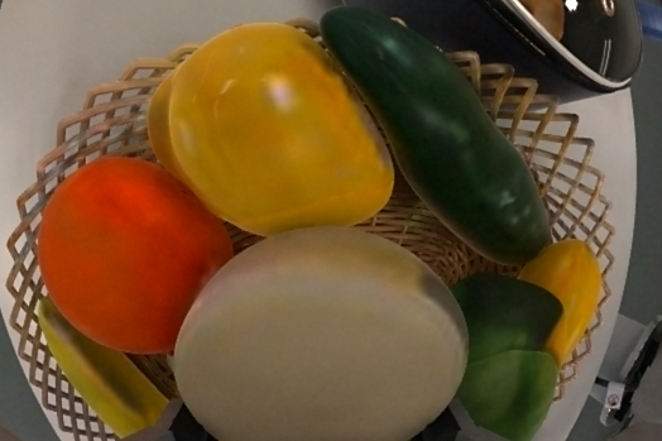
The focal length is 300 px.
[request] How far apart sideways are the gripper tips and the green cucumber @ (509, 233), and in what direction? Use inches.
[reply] 3.0 inches right
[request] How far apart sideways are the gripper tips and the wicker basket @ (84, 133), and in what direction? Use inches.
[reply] 3.2 inches left
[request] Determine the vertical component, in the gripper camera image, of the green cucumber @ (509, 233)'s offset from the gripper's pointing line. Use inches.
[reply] 2.3 inches up
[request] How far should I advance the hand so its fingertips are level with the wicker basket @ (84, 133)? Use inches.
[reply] 0.4 inches
